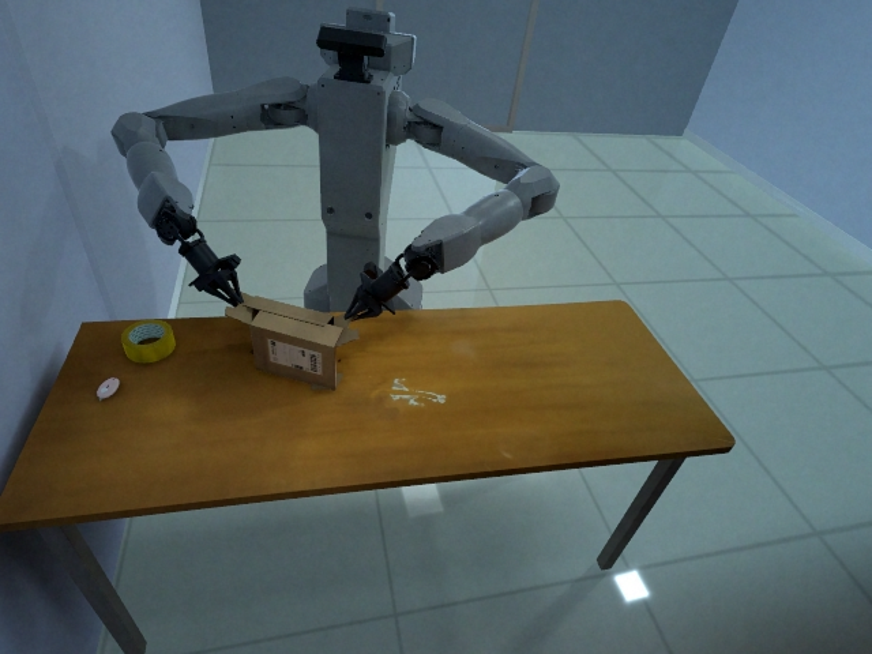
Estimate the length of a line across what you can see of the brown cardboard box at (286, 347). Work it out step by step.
True span ~ 17.2 cm
Edges: (281, 376), (295, 305)
Span in pixels = sqrt((295 - 281)**2 + (376 - 305)**2) = 72 px
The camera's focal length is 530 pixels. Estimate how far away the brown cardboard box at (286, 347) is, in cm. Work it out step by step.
Depth = focal length * true span / span in pixels = 530 * 17.2 / 72 = 126.6 cm
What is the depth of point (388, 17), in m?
1.512
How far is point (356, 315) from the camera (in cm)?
121.2
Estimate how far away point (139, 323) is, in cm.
128.4
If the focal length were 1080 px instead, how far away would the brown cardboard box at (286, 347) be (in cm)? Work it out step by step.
Depth = focal length * true span / span in pixels = 1080 * 17.2 / 72 = 258.0 cm
